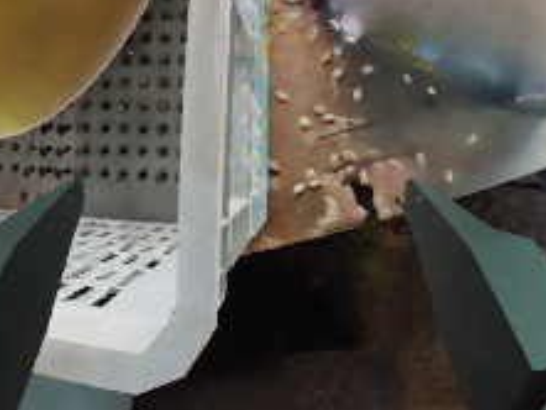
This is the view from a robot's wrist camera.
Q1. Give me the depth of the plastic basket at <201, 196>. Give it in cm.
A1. around 15.3 centimeters

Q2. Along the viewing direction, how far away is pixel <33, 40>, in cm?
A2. around 26.2 centimeters

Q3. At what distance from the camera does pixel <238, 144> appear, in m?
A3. around 0.266 meters

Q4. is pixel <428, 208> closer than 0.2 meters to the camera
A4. yes

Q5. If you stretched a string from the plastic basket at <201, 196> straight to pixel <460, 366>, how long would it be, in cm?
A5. around 9.9 centimeters

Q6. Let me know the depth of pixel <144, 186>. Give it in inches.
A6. around 17.2 inches

